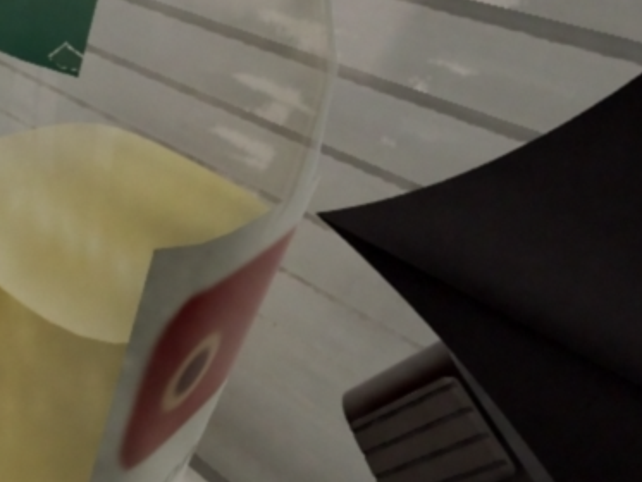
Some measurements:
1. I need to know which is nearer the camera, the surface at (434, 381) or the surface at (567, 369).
the surface at (567, 369)
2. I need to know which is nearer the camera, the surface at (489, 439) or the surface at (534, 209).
the surface at (534, 209)
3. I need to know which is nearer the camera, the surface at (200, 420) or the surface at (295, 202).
the surface at (295, 202)
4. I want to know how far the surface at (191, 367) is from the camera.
Its depth is about 0.080m.
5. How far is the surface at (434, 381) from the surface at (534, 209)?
Just about 0.085m.
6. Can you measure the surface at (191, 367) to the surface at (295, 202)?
Close to 0.030m.
